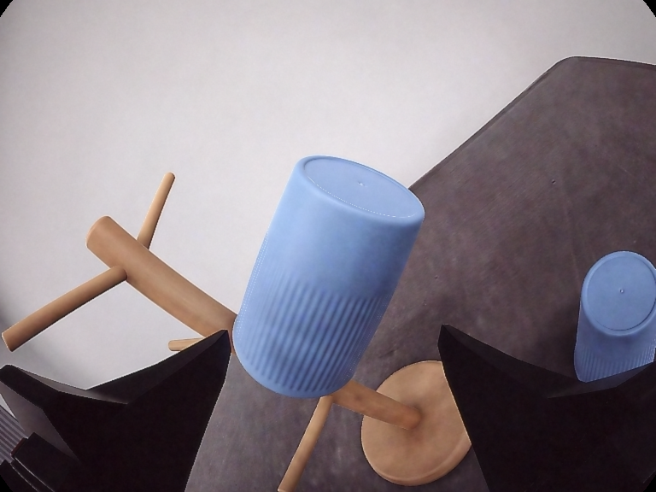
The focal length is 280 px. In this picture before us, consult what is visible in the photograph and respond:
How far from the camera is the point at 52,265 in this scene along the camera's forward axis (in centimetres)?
77.3

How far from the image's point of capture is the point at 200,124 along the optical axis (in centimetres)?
52.7

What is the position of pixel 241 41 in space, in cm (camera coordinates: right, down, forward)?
(-17.6, -41.5, 43.3)

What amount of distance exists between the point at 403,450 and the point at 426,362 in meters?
0.103

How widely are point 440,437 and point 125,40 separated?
2.984 ft

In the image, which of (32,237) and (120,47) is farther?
(32,237)

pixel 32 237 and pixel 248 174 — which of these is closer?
pixel 248 174

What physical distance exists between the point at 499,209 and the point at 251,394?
1.991ft

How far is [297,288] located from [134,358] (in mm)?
1477

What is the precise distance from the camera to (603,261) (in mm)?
109

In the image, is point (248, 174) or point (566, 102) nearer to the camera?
point (566, 102)

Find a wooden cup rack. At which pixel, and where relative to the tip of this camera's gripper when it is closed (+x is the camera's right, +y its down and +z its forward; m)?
(407,438), offset (0.079, 0.162, 0.128)

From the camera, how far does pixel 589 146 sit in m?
0.249

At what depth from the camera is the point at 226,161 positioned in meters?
0.577

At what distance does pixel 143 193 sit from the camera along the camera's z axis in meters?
0.615

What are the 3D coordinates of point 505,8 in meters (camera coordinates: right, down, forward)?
(0.390, -0.523, 0.352)

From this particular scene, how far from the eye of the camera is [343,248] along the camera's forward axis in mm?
90

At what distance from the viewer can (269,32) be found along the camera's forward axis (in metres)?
0.426
